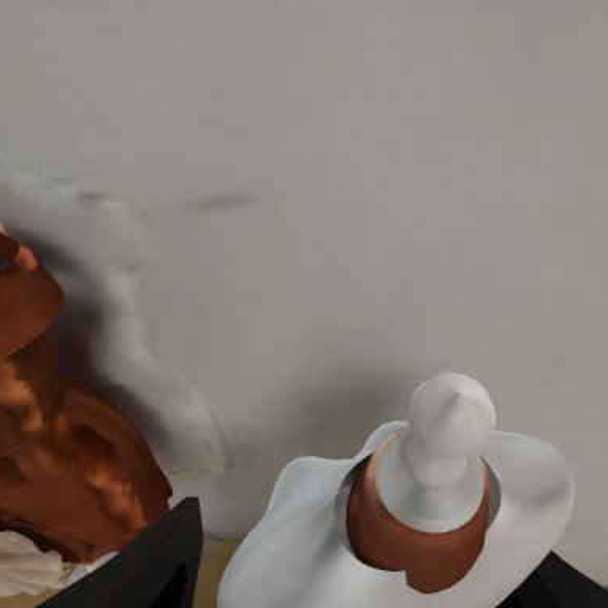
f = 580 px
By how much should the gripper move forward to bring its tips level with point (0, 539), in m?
~0.028 meters
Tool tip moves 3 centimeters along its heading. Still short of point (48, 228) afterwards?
Yes
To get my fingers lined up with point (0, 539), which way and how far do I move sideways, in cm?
Left by 10.6 centimeters
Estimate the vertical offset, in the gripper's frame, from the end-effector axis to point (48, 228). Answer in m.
Up by 0.058 meters
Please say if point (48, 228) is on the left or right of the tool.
Left
